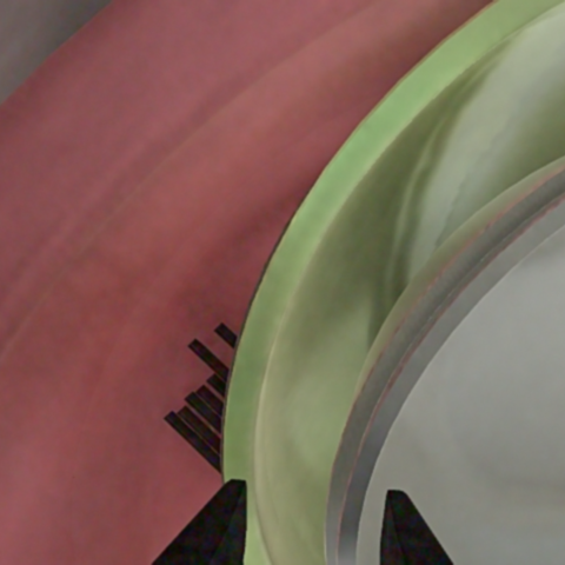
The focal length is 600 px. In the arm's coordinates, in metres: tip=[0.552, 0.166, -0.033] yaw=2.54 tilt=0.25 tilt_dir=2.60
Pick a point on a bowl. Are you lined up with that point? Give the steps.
Bowl: pixel (500, 223)
Going straight down, the gripper lands at: (285, 395)
Gap right in the picture ≈ 0.029 m
Gap up in the picture ≈ 0.050 m
Picture right, in the arm's axes = (cos(yaw), sin(yaw)) = (cos(2.54), sin(2.54)) = (-0.824, 0.566)
Picture up, in the arm's axes = (-sin(yaw), cos(yaw)) = (-0.566, -0.824)
Move = gap right × picture right + gap up × picture up = 0.029 × (-0.824, 0.566) + 0.050 × (-0.566, -0.824) = (-0.052, -0.025) m
New position = tip + move = (0.552, 0.166) + (-0.052, -0.025) = (0.500, 0.141) m
Distance to move = √((-0.052)² + (-0.025)²) = 0.058 m
Lined up (within 0.02 m)? 0.058 ≥ 0.02, so no
